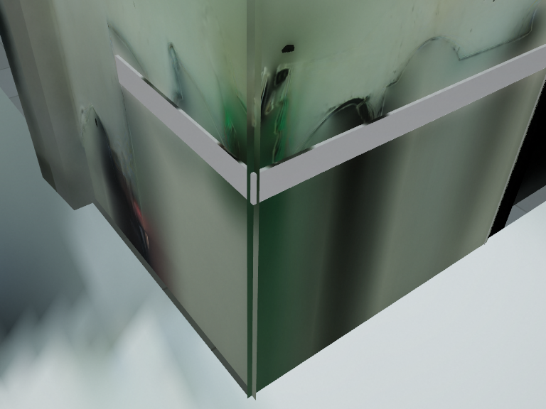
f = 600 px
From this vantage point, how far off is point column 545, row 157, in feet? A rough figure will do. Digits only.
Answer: 8
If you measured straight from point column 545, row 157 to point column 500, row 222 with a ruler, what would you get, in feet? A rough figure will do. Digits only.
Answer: 1
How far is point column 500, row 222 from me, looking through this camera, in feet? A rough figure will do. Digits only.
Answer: 7
